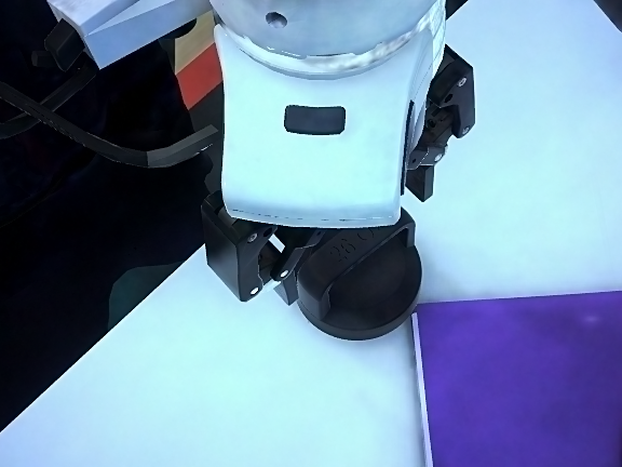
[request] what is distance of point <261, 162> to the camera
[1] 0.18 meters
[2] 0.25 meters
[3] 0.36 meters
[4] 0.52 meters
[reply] 3
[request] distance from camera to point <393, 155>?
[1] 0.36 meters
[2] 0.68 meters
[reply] 1
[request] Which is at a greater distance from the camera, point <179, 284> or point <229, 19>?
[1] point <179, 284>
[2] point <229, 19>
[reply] 1
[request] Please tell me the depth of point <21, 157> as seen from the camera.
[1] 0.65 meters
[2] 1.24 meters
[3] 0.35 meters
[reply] 1
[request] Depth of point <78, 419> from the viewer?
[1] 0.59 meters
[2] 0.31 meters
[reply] 1
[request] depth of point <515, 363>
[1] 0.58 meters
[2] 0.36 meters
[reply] 1
